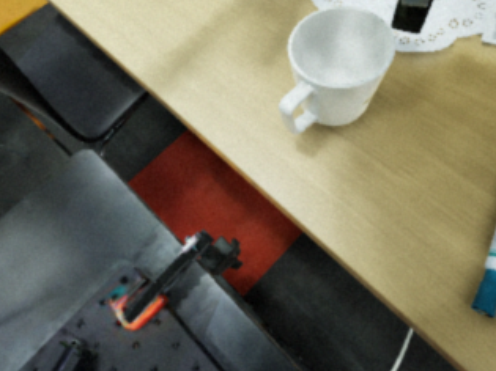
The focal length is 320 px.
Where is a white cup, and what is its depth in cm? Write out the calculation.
Location: (351, 38)
Opposite edges: (330, 125), (347, 6)
Apparent span = sqrt((347 - 330)**2 + (125 - 6)**2) = 120 px
True span ~ 11.6 cm
Distance = focal length * true span / apparent span = 320 * 11.6 / 120 = 30.9 cm
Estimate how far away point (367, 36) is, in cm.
31.7
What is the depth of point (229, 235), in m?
1.077
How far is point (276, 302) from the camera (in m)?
0.974
